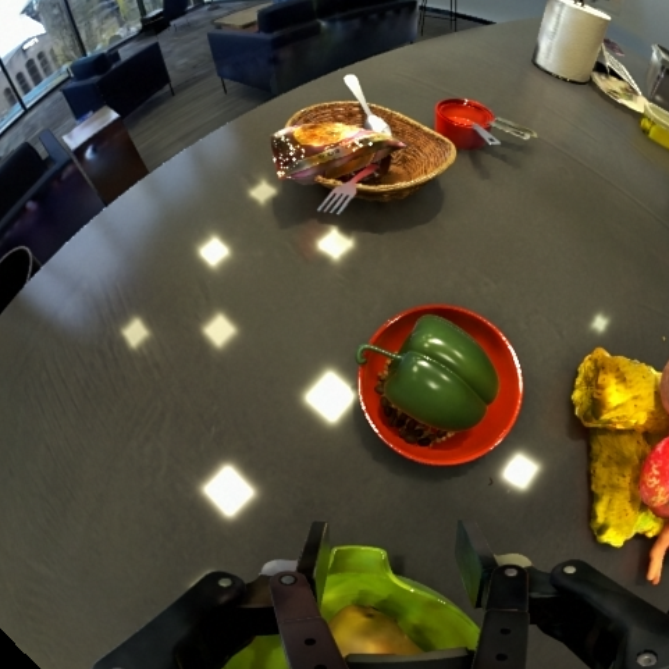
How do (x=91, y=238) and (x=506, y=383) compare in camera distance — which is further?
(x=91, y=238)

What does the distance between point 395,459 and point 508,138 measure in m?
0.522

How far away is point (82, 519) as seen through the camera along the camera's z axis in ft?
0.912

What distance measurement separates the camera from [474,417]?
229mm

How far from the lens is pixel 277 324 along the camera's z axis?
353 millimetres

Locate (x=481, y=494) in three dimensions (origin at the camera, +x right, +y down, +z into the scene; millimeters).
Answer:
(125, 146, 266)

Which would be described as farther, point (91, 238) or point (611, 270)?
point (91, 238)

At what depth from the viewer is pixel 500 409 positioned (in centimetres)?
27.1

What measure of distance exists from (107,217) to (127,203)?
0.040 metres

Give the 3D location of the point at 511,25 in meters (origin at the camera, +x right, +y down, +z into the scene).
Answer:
(0.624, -1.129, 0.775)

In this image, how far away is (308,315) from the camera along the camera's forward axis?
0.354 meters

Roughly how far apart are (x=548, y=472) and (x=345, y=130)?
429 mm

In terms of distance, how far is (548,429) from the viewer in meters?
0.279

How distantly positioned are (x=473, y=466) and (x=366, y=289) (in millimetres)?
207

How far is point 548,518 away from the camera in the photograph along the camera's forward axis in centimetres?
24.5

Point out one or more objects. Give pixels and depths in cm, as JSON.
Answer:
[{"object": "green bell pepper", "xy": [436, 352], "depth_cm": 22.5}]

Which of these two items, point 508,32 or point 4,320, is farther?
point 508,32

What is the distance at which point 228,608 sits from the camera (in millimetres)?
75
